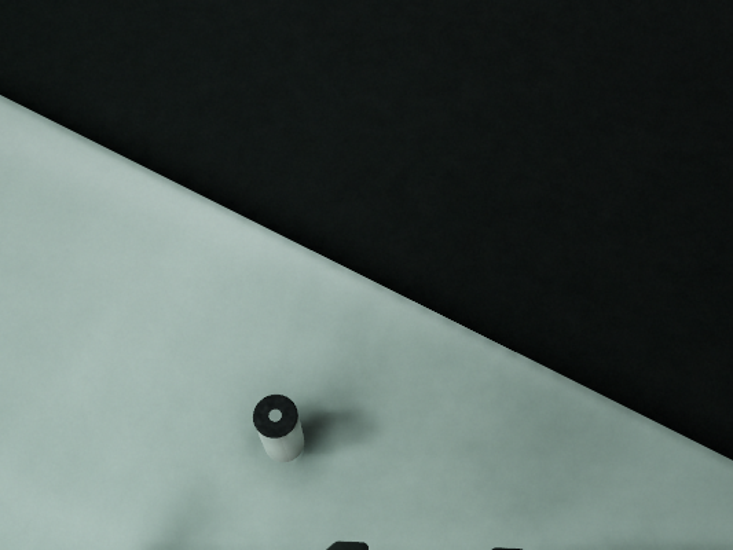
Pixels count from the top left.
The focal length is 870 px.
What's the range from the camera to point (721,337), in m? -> Around 0.182 m.
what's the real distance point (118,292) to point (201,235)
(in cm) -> Around 2.0 cm.
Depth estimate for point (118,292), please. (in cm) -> Around 17.9 cm.
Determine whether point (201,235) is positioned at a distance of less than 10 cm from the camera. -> No.
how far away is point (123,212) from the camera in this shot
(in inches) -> Around 7.3 in.
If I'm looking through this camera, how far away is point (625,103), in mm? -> Around 207 mm.
